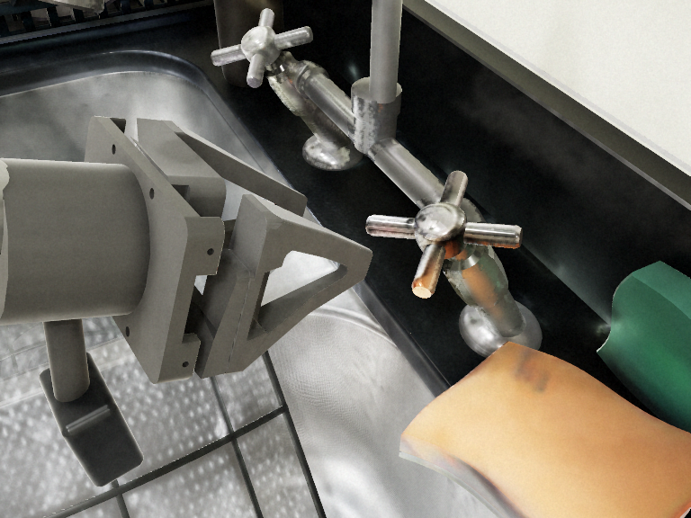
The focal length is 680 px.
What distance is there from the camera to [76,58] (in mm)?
635

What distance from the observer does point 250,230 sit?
237 millimetres

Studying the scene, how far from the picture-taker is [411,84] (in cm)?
50.6

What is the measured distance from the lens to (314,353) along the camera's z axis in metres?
0.450

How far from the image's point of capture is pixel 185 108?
673 mm

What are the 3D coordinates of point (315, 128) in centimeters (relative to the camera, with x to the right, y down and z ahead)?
(-2.2, -9.5, 49.1)

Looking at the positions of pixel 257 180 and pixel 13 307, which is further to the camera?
pixel 257 180

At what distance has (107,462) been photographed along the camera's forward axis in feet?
0.922

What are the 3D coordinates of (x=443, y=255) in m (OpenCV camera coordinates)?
(0.042, -0.001, 0.293)

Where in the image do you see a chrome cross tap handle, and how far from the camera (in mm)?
(270, 44), 429 mm

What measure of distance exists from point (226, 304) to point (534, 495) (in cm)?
16.2

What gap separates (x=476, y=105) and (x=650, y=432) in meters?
0.227

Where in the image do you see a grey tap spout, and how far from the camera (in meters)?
(381,58), 0.349 meters

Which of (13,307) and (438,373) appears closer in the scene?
(13,307)

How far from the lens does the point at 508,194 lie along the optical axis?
1.446ft

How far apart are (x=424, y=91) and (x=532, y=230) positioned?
0.136m

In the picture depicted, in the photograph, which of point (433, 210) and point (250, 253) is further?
point (433, 210)

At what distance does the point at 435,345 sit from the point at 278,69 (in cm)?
20.9

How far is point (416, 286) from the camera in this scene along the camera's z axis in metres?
0.283
